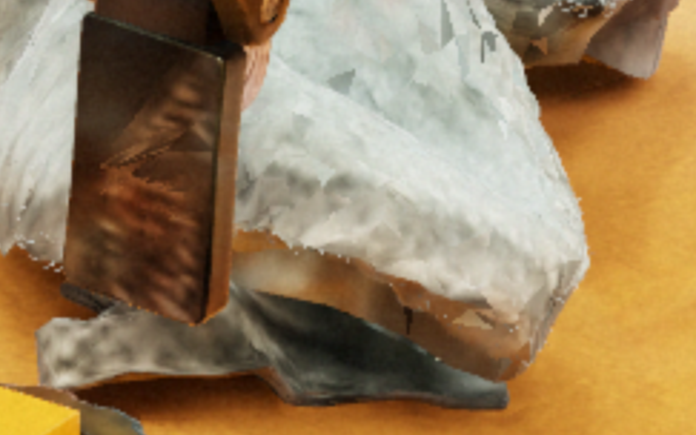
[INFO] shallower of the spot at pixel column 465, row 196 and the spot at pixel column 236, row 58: the spot at pixel column 236, row 58
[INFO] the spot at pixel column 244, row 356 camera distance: 514 mm
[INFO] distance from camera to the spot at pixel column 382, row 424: 513 mm
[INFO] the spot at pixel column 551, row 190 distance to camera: 518 mm
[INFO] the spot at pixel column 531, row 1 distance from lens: 551 mm
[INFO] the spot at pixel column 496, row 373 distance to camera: 508 mm
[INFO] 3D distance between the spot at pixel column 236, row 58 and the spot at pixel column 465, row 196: 75 mm
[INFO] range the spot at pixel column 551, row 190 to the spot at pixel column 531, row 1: 45 mm
